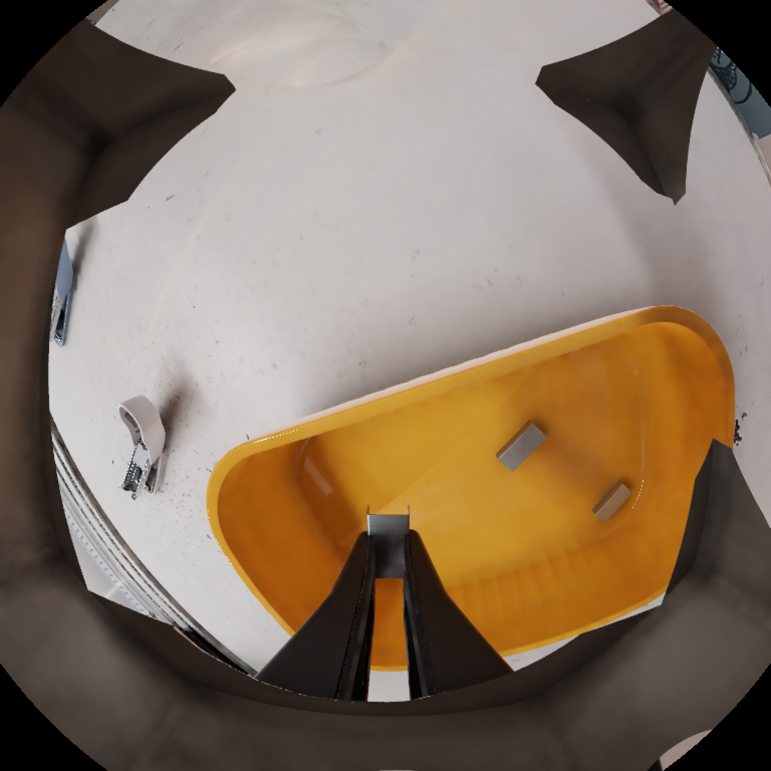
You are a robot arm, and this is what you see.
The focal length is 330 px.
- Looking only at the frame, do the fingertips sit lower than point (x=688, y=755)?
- no
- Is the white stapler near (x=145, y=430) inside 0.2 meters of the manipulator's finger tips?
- yes
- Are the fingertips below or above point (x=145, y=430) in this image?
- below
